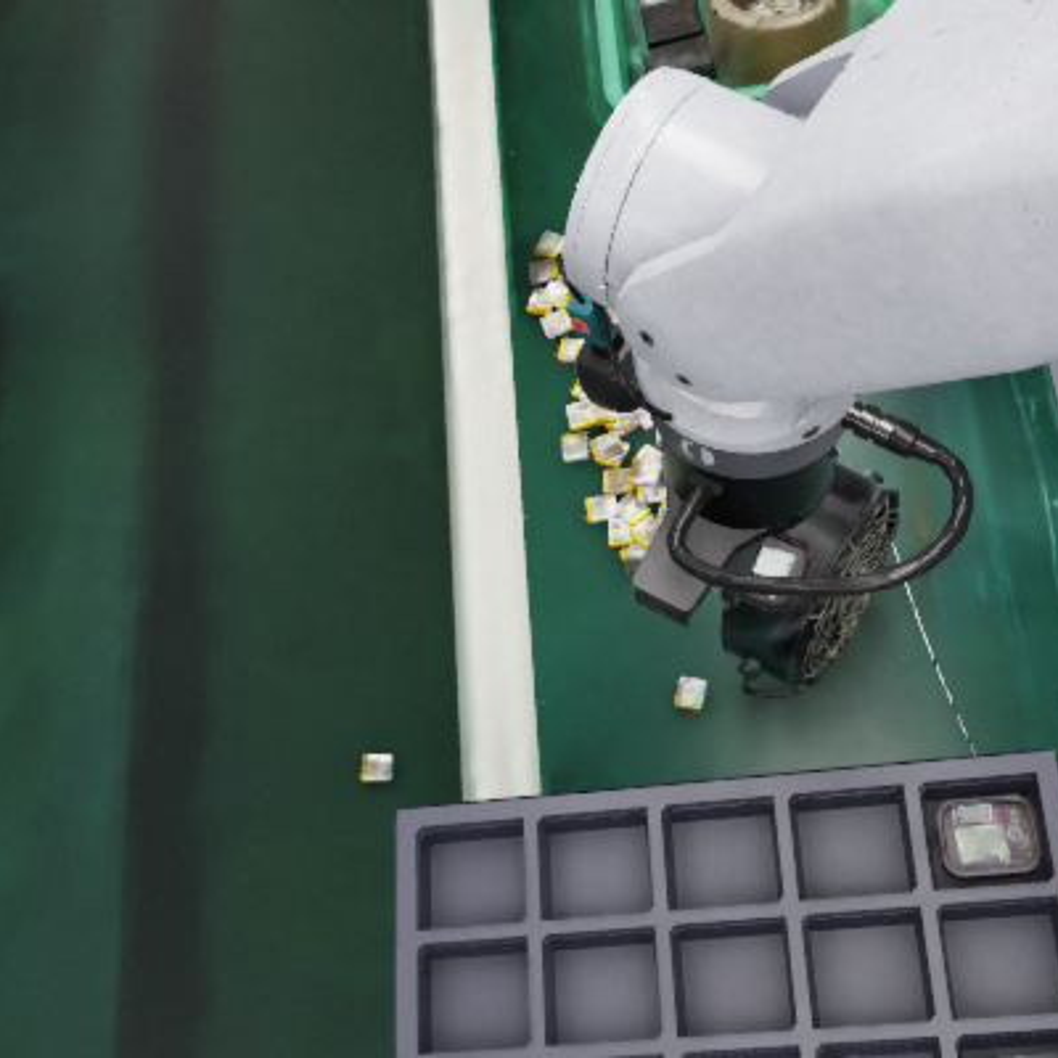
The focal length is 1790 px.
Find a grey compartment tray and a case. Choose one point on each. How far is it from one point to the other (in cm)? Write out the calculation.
Grey compartment tray: at (519, 1003), depth ≈ 79.5 cm
Case: at (990, 837), depth ≈ 77.7 cm
Difference in the image plane ≈ 21.8 cm
Depth difference = 79.5 - 77.7 = 1.8 cm
Distance = √(difference in the image plane² + depth difference²) = √(21.8² + 1.8²) = 21.9 cm
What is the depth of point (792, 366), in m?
0.508
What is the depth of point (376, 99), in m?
1.327
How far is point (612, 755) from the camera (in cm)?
103.7
